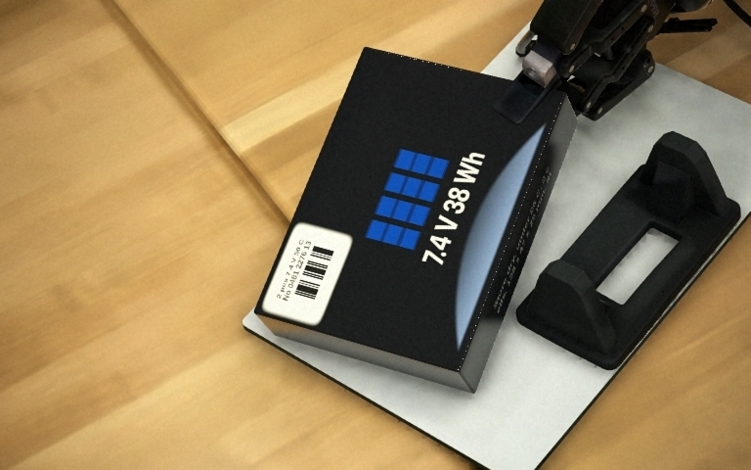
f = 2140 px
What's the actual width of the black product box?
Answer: I'd say 13.4 cm.
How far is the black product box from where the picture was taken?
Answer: Somewhere near 118.6 cm.
